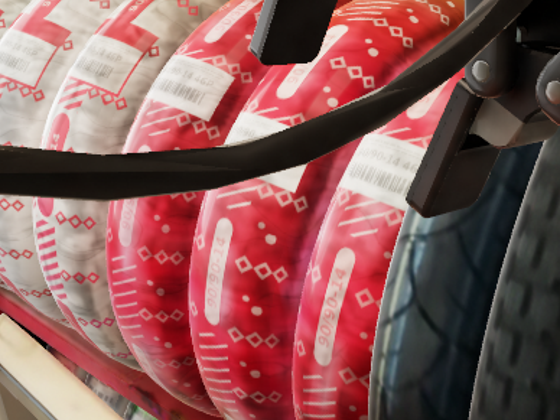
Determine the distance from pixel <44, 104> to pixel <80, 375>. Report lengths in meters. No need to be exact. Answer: 0.56 metres
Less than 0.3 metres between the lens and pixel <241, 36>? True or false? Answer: False
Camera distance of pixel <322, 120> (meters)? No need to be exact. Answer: 0.11 metres
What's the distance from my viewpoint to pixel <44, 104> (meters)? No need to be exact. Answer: 0.87 metres
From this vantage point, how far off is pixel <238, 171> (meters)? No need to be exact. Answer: 0.10 metres
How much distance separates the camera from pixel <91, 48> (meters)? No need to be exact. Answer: 0.82 metres
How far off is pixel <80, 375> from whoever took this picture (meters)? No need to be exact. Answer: 1.30 metres
